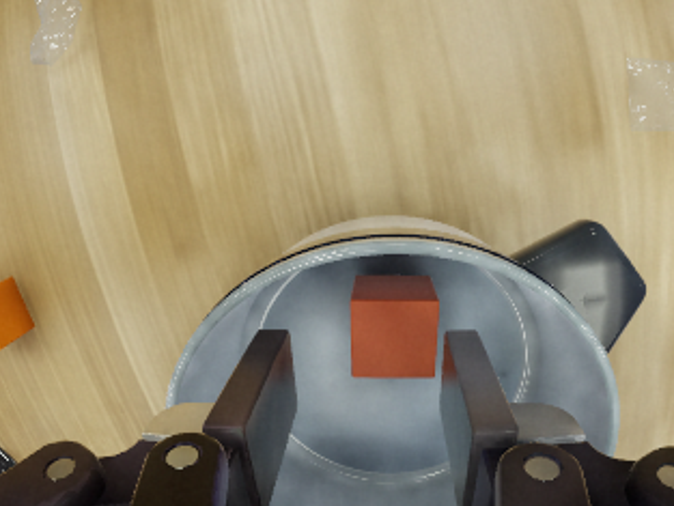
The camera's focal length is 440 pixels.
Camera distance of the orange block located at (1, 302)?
15.5 cm.

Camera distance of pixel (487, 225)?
14.3 cm.

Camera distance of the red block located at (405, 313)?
12.3 cm.

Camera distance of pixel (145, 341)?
16.7 cm.

